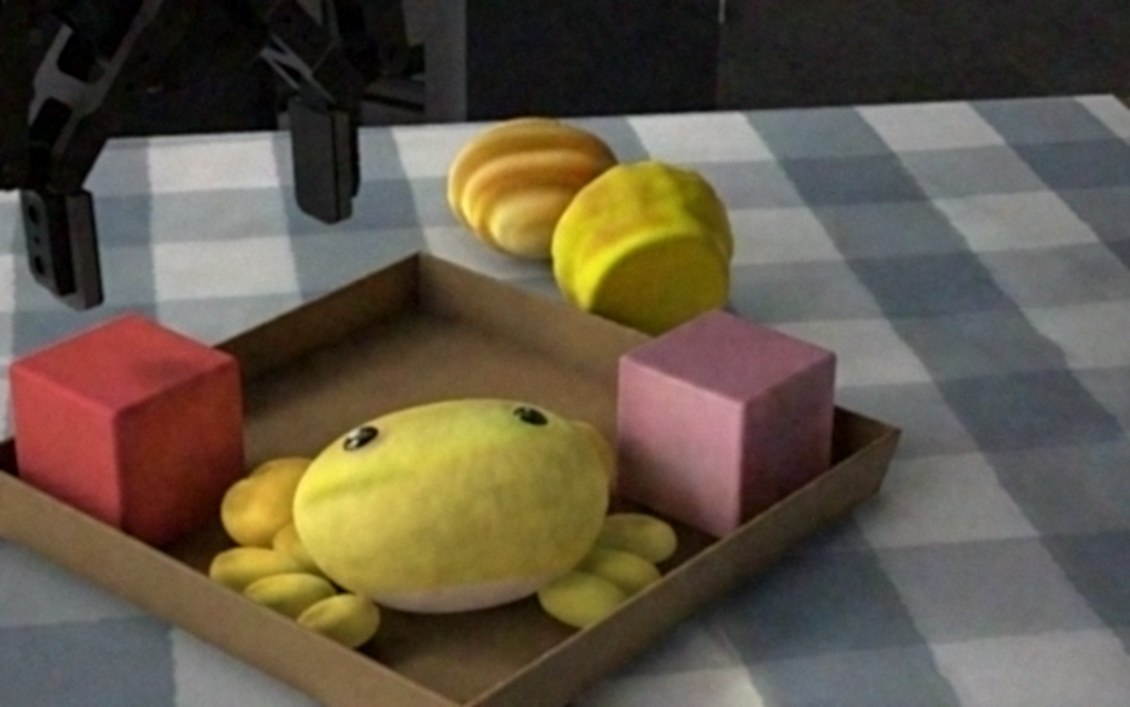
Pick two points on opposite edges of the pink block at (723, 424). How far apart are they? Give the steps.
Physical size ≈ 7.4 cm
Endpoints: (715, 536), (731, 313)
Size in the image = √((731 − 715)² + (536 − 313)²) = 224 px
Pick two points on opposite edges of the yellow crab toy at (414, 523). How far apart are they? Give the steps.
Physical size ≈ 11.1 cm
Endpoints: (235, 539), (606, 507)
Size in the image = √((606 − 235)² + (539 − 507)²) = 372 px
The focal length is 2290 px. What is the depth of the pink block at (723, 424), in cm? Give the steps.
Depth = focal length × physical size ÷ size in the image = 2290 × 7.4 ÷ 224 = 75.7 cm
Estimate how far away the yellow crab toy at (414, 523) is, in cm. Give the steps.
Depth = focal length × physical size ÷ size in the image = 2290 × 11.1 ÷ 372 = 68.3 cm
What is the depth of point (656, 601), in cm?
64.0
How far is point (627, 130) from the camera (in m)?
1.022
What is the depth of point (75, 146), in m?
0.647
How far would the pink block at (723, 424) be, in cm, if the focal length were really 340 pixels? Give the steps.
Depth = focal length × physical size ÷ size in the image = 340 × 7.4 ÷ 224 = 11.2 cm
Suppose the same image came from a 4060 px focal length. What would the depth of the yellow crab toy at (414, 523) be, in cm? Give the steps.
Depth = focal length × physical size ÷ size in the image = 4060 × 11.1 ÷ 372 = 121.1 cm
